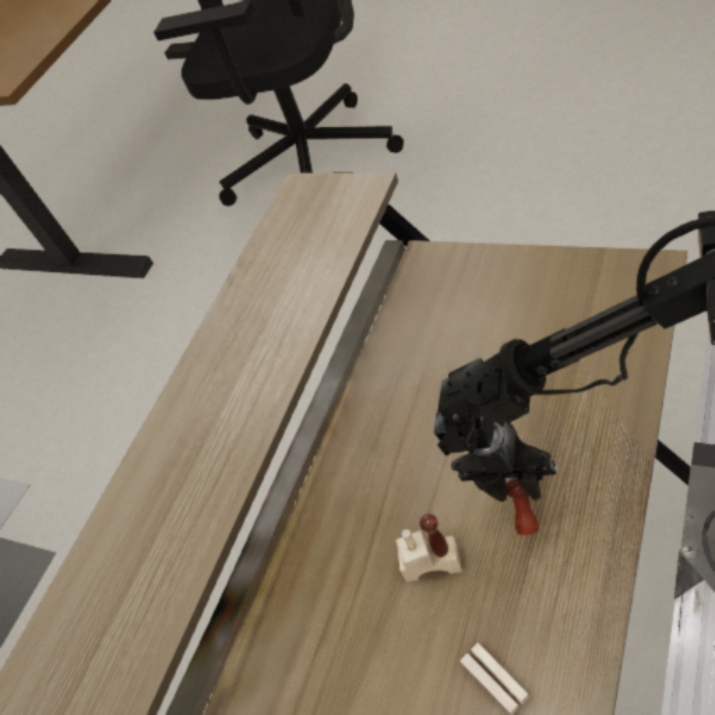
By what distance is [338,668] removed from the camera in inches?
32.82

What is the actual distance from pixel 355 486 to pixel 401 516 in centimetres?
7.5

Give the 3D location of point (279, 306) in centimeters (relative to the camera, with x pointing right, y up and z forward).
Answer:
(-10.0, 6.6, 101.4)

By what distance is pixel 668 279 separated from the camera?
0.559m

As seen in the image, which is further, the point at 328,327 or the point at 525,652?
the point at 328,327

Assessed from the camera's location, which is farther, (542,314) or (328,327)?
(542,314)

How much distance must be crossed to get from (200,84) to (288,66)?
0.274 meters

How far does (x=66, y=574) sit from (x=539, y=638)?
500 millimetres

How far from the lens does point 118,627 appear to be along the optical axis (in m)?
0.785

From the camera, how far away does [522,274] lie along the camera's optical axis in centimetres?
111.4

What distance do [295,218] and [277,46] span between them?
53.21 inches

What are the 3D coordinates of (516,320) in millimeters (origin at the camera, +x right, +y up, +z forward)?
(214, 50, 1065)

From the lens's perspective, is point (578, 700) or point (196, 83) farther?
point (196, 83)

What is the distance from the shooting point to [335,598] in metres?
0.884

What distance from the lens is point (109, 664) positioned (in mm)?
762

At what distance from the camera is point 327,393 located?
1.077 m

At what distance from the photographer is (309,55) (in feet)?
7.172

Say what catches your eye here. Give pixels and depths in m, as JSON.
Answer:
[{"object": "dark red bowling pin", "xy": [436, 541], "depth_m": 0.821}, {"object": "wooden bar", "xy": [507, 683], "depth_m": 0.767}]
